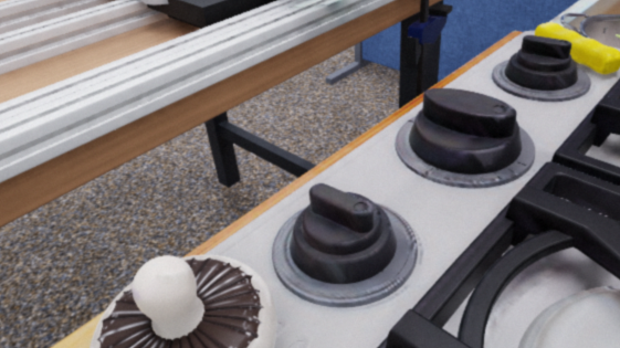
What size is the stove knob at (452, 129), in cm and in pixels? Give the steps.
Real size: about 4.5 cm
Endpoints: (414, 120), (521, 146)
Size in the image = sqrt((521 - 414)^2 + (146 - 120)^2) = 110 px
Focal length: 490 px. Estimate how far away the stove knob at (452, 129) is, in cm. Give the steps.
Depth = focal length * real size / size in the image = 490 * 4.5 / 110 = 20.0 cm
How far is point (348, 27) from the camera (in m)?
0.394
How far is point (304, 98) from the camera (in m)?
1.391
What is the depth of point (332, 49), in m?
0.388
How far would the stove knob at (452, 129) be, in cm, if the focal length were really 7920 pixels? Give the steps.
Depth = focal length * real size / size in the image = 7920 * 4.5 / 110 = 324.0 cm
